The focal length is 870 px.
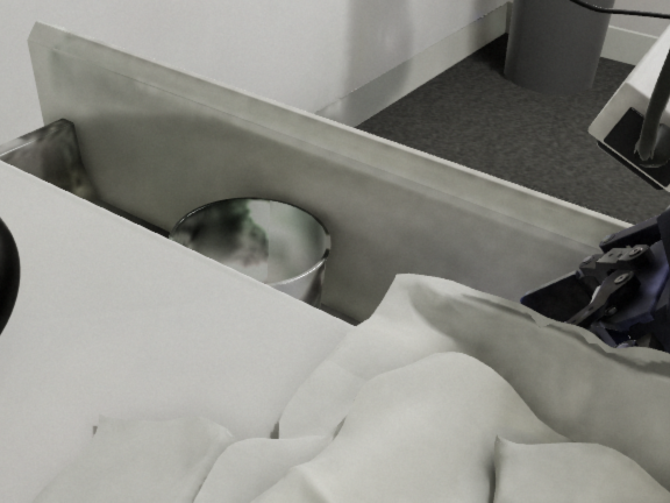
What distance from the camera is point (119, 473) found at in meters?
0.240

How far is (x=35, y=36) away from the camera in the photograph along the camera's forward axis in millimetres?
699

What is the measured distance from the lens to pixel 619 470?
228 millimetres

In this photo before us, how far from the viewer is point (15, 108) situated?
1.461 metres

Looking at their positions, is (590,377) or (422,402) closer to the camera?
(422,402)

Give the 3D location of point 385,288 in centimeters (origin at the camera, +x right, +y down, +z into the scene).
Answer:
(3.5, 2.5, 59.7)

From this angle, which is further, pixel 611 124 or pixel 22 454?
pixel 611 124

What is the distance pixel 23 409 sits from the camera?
0.868ft

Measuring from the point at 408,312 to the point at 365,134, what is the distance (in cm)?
28.0

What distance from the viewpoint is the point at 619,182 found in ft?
7.438

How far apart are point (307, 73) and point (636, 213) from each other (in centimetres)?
88.3

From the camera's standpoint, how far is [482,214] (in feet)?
1.719

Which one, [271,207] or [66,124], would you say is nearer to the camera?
[271,207]

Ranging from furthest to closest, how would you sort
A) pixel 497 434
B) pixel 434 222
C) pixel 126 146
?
1. pixel 126 146
2. pixel 434 222
3. pixel 497 434

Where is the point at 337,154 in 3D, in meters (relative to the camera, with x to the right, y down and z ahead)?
(0.002, -0.064, 0.567)

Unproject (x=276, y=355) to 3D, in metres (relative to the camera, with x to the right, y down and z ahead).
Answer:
(-0.020, 0.035, 0.291)

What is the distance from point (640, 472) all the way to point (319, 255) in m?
0.381

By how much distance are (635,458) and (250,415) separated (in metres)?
0.114

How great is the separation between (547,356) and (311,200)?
0.339m

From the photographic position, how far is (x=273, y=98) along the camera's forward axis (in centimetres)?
209.6

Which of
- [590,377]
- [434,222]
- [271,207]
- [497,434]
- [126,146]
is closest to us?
[497,434]

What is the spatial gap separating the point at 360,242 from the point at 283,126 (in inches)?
3.73

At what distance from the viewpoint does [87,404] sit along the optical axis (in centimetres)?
26.8
